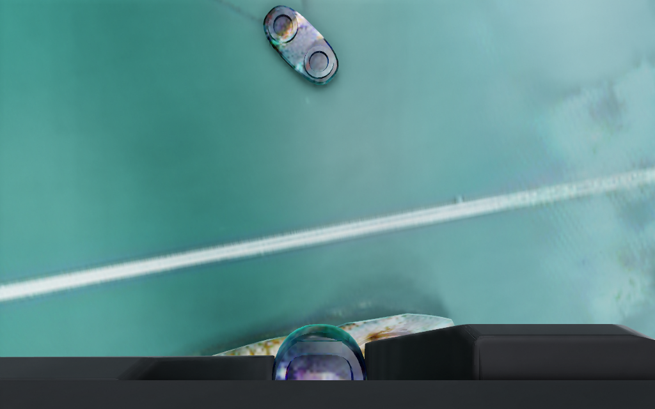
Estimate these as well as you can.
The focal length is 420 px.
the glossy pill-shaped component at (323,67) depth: 165 millimetres
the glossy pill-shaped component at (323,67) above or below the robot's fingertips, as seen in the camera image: above
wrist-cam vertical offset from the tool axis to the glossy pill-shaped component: 98 millimetres up
